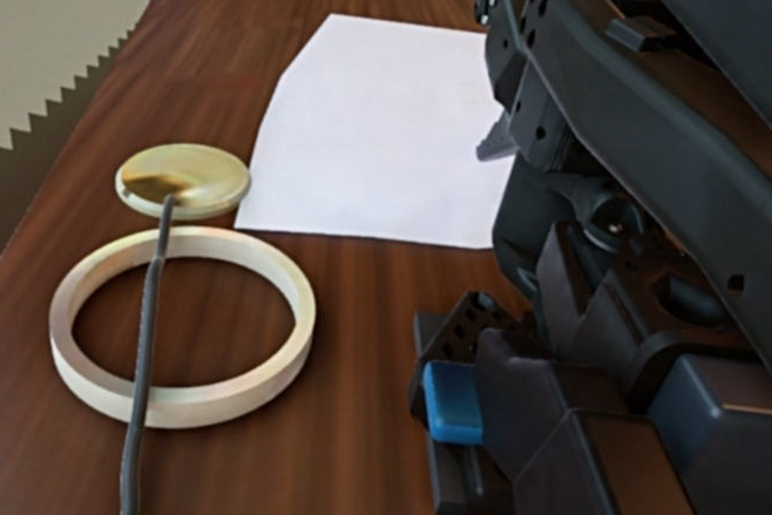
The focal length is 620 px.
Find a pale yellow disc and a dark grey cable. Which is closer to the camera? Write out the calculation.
Pale yellow disc: pixel (216, 189), depth ≈ 30.0 cm
Dark grey cable: pixel (136, 438), depth ≈ 17.1 cm
Comparison: 17.1 < 30.0
Closer to the camera: dark grey cable
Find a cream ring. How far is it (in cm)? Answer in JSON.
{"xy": [229, 406], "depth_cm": 19.2}
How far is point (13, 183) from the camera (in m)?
1.63
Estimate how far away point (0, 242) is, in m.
1.42
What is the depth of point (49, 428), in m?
0.19
